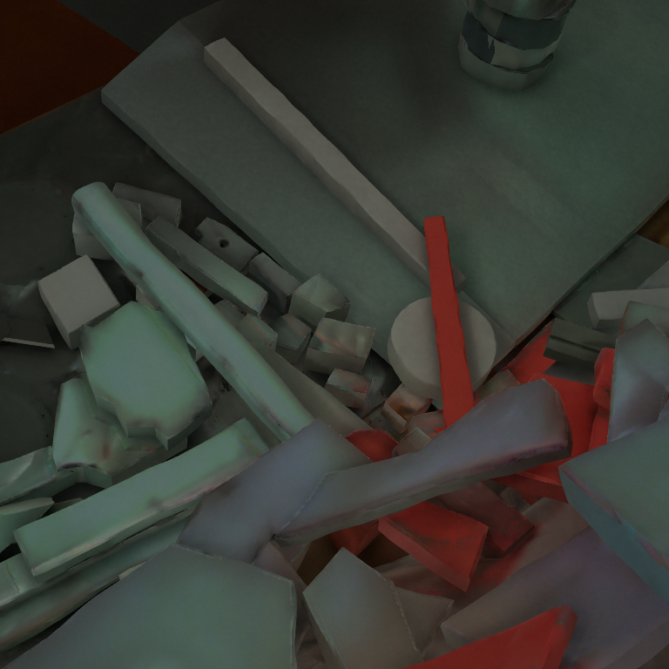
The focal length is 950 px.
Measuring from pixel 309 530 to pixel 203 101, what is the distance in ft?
1.345

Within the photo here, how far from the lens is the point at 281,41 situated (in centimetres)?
80.4

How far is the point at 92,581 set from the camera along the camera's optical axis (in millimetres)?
567

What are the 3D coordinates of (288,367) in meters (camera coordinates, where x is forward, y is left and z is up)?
(0.622, 0.030, -0.021)

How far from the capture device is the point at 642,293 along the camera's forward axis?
55.7cm

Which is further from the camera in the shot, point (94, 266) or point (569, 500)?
point (94, 266)

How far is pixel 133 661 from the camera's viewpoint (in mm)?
403

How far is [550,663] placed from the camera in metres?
0.351

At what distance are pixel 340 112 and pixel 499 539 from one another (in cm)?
39.0

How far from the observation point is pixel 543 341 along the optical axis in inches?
28.07

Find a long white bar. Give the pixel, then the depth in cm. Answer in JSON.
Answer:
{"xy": [334, 165], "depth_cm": 72.3}

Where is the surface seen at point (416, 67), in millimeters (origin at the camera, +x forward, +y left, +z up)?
(812, -70, 227)

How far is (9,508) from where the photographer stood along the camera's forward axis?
56.6cm

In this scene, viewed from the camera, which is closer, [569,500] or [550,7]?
[569,500]

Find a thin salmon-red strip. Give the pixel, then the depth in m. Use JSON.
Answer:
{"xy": [447, 310], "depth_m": 0.658}

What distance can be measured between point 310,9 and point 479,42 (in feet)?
0.498

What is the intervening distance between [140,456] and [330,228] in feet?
0.753

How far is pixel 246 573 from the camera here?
1.394ft

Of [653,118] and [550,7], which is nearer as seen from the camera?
[550,7]
